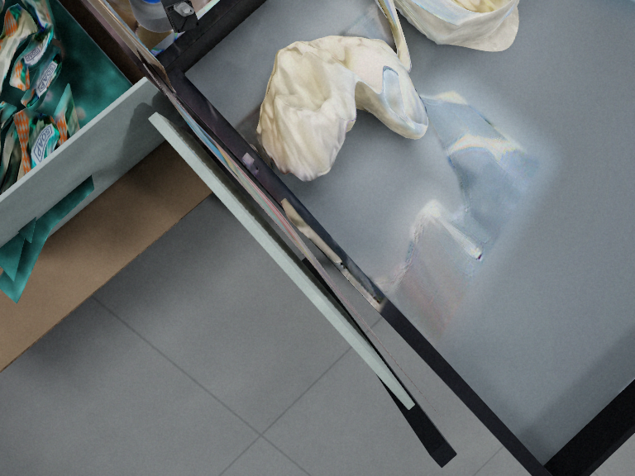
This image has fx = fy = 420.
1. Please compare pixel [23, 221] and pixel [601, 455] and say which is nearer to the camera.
pixel [23, 221]
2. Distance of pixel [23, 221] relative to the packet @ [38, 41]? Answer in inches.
8.7
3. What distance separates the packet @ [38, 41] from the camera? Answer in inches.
20.2
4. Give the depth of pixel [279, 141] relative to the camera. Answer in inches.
23.2
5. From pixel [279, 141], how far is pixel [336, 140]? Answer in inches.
3.2
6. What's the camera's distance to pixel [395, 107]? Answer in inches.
23.4
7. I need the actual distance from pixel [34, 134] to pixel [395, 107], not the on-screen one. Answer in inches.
18.9
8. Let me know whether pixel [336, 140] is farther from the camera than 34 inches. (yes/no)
no
